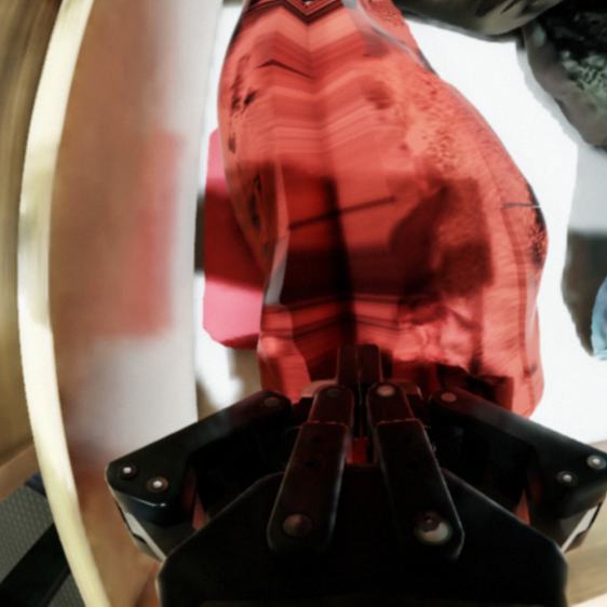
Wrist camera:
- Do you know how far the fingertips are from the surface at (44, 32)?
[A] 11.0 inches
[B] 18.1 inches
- [A] 11.0 inches
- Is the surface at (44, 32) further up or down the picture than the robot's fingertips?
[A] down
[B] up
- [B] up
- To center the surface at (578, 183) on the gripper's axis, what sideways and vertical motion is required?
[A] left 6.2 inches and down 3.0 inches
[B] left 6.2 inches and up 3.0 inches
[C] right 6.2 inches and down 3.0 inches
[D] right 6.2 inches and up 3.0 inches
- [D] right 6.2 inches and up 3.0 inches
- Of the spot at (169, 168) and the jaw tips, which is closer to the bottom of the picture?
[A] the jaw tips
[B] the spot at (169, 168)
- [A] the jaw tips
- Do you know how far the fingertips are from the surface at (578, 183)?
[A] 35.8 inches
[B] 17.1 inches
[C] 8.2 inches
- [C] 8.2 inches
